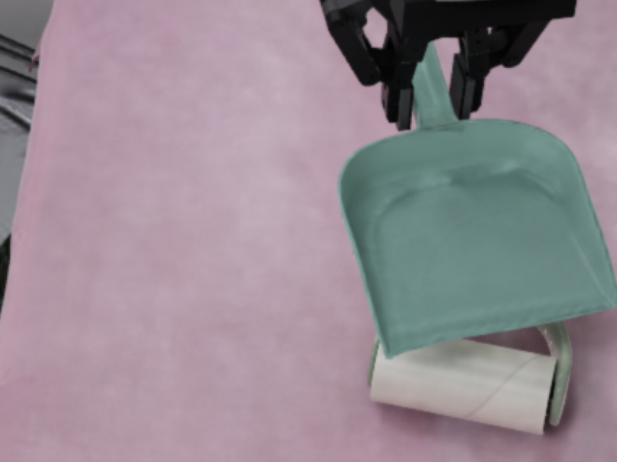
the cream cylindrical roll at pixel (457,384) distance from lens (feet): 4.5
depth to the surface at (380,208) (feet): 4.5
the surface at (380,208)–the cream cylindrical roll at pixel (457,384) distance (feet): 0.4
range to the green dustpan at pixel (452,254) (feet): 4.5
